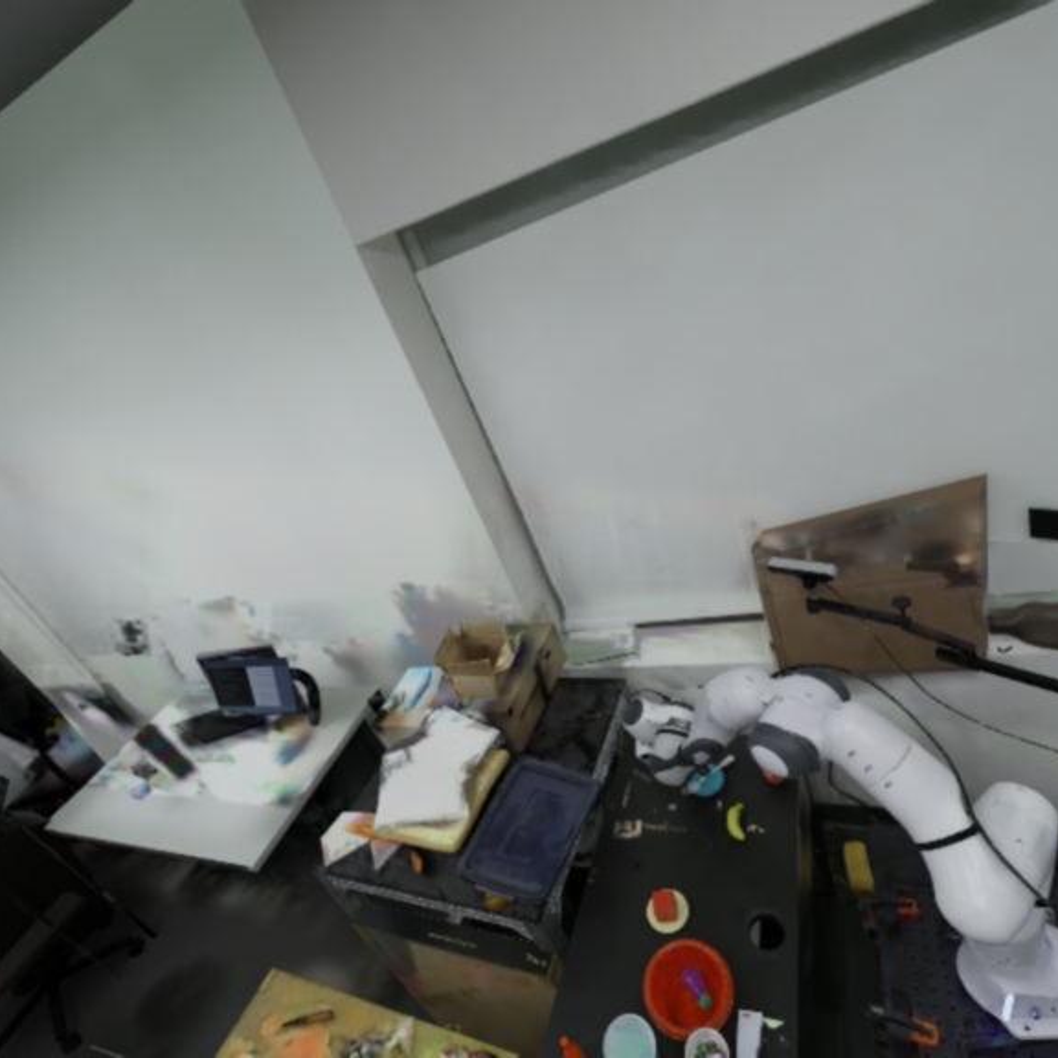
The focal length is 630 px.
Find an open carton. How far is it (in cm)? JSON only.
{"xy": [489, 669], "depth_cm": 184.7}
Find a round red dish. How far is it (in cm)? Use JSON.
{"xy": [673, 1014], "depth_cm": 125.8}
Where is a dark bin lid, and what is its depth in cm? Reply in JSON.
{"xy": [511, 864], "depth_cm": 153.4}
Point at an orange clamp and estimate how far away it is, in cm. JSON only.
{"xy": [932, 1033], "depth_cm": 108.2}
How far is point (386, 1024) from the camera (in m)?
1.41
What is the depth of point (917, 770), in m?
0.95
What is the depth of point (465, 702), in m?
1.87
